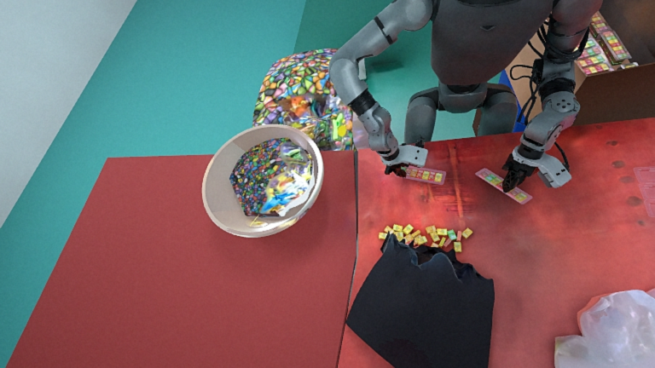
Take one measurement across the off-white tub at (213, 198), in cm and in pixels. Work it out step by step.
Real size ≈ 40.0 cm
Opposite edges: (205, 209), (319, 152)
Apparent size = sqrt((319 - 205)^2 + (209 - 152)^2) = 127 px
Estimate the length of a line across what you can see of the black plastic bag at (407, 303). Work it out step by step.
Real size ≈ 30.0 cm
Opposite edges: (359, 290), (491, 327)
Apparent size = sqrt((491 - 359)^2 + (327 - 290)^2) = 137 px
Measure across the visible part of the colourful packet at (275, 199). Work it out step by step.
Real size ≈ 9.8 cm
Opposite edges: (275, 186), (275, 217)
Apparent size = 217 - 186 = 31 px
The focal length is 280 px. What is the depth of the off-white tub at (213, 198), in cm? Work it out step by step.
Distance = focal length * real size / apparent size = 280 * 40.0 / 127 = 88.2 cm
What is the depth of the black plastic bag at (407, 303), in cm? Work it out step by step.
Distance = focal length * real size / apparent size = 280 * 30.0 / 137 = 61.3 cm
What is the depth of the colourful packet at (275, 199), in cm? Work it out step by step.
Distance = focal length * real size / apparent size = 280 * 9.8 / 31 = 88.5 cm
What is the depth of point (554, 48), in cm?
58.2
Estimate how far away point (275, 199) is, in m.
0.883
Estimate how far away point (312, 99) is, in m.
1.347
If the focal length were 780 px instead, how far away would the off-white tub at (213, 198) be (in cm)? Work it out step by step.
Distance = focal length * real size / apparent size = 780 * 40.0 / 127 = 245.7 cm
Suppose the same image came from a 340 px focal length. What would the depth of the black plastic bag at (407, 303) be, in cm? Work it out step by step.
Distance = focal length * real size / apparent size = 340 * 30.0 / 137 = 74.5 cm
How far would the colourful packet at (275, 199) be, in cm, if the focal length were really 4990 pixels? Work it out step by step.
Distance = focal length * real size / apparent size = 4990 * 9.8 / 31 = 1577.5 cm
